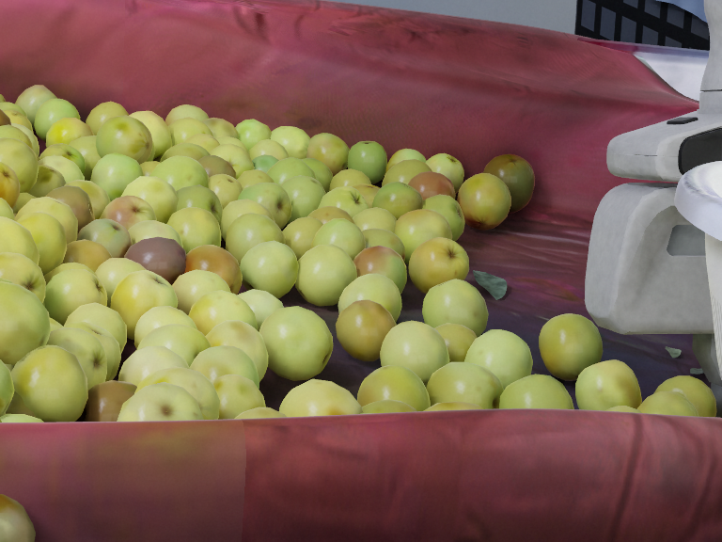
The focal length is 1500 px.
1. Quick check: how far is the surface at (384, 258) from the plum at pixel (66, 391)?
approximately 29.7 centimeters
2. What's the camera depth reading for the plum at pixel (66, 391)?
approximately 60.8 centimeters
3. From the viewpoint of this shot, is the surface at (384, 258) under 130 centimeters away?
yes
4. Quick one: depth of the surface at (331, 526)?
approximately 51.9 centimeters
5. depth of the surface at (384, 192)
approximately 97.7 centimeters
